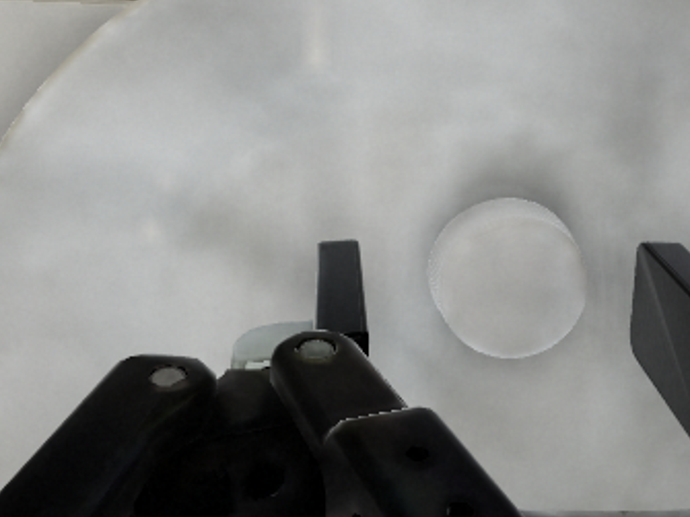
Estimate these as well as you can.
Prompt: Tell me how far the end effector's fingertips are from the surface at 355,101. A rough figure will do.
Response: 0.04 metres

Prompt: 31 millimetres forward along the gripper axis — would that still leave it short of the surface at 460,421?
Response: no

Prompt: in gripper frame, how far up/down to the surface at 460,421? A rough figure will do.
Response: 0.04 metres down

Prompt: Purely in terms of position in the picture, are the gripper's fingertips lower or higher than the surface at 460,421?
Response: higher

